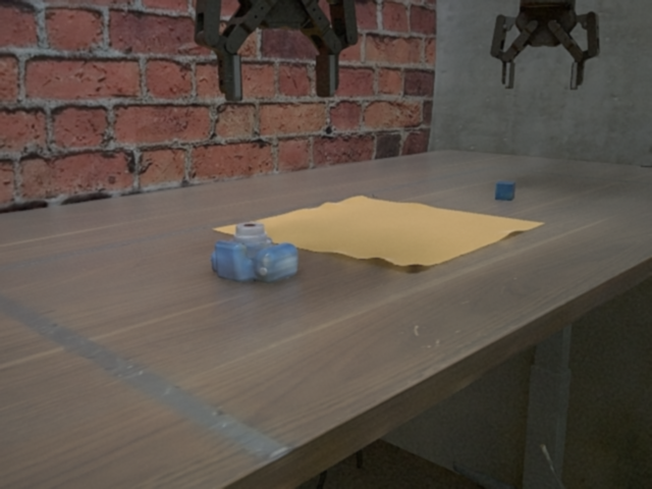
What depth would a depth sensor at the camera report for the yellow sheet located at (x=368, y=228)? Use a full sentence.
The yellow sheet located at (x=368, y=228) is at a depth of 0.87 m.
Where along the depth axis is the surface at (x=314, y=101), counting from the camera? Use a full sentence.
From where the picture was taken, the surface at (x=314, y=101) is about 1.39 m away.
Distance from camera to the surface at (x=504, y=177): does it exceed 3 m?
no
